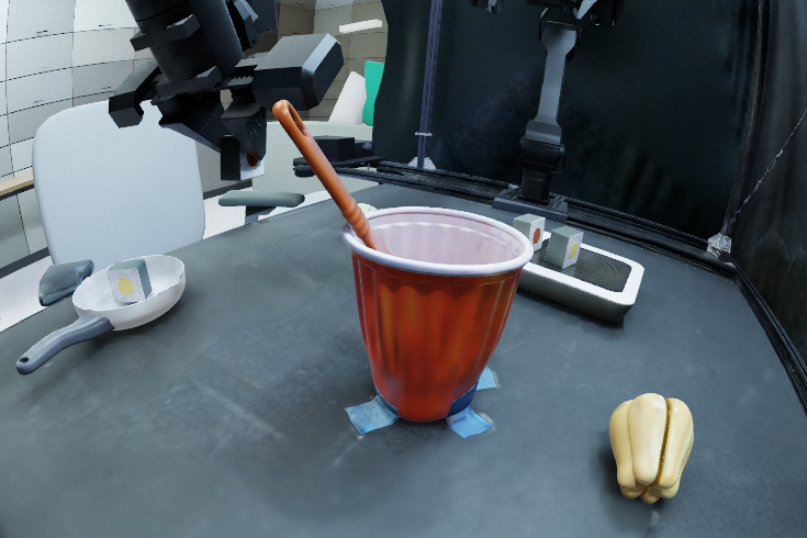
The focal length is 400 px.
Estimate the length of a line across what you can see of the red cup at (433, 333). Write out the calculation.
True size ≈ 13.1 cm
Opposite edges: (429, 421), (439, 208)
Size in the image = √((439 − 429)² + (421 − 208)²) = 213 px
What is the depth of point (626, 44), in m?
0.642
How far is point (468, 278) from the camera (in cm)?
17.0
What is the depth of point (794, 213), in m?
0.385
